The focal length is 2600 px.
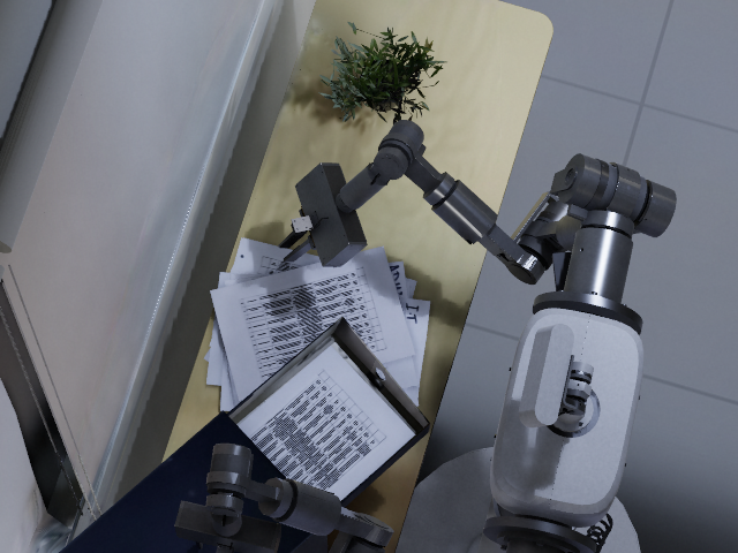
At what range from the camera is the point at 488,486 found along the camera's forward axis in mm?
5157

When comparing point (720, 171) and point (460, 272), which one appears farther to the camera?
point (720, 171)

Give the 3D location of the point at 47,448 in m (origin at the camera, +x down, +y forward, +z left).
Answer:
(0.286, 4.318, 0.533)

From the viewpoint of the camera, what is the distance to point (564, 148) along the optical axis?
5.68m

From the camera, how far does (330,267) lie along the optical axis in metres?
4.76

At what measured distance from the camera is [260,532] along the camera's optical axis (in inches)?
163.61

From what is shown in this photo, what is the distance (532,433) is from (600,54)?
77.24 inches

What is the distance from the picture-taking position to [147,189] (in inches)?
162.96

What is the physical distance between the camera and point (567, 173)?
4.17 metres

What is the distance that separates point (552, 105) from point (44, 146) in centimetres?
270.4

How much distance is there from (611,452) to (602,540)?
738mm

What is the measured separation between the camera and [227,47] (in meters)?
4.53

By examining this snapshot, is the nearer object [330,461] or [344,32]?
[330,461]

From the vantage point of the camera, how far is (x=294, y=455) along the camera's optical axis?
4.45 m

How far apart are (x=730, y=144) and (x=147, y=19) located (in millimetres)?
2249

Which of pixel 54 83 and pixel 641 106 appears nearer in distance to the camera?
pixel 54 83

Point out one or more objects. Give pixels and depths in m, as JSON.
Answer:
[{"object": "green plant", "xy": [375, 75], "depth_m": 4.662}, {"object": "white papers", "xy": [355, 368], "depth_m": 4.499}]

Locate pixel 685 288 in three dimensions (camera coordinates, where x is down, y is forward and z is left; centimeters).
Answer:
(2.6, 558.2, -68.0)
